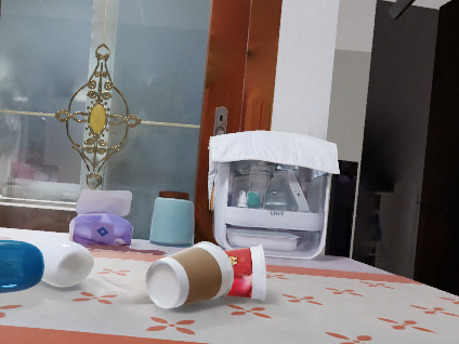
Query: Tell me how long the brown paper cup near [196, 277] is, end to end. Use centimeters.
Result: 10.6 cm
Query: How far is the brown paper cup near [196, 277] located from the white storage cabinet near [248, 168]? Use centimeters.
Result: 68.1 cm
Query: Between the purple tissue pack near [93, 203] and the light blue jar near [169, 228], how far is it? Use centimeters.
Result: 19.4 cm
